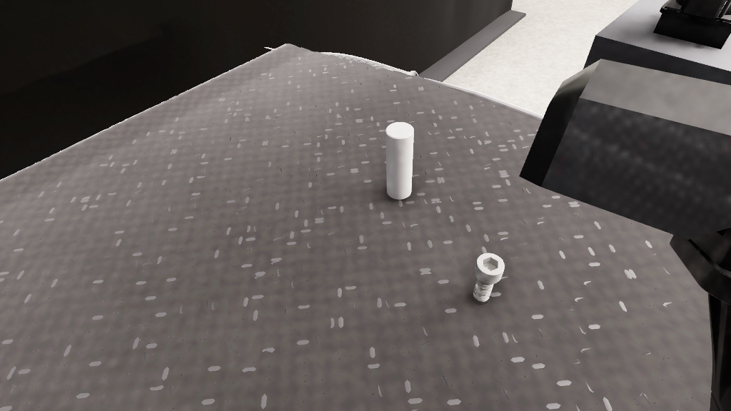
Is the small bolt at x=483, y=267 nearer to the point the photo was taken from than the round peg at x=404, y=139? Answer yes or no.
Yes
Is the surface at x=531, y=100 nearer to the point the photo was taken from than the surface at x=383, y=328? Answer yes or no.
No
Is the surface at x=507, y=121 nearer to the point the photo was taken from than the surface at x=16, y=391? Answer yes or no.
No
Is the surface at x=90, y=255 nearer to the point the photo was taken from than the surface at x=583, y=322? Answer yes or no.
No
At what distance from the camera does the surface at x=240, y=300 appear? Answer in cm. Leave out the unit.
21.5
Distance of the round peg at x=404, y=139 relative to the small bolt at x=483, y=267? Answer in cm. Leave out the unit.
8.2
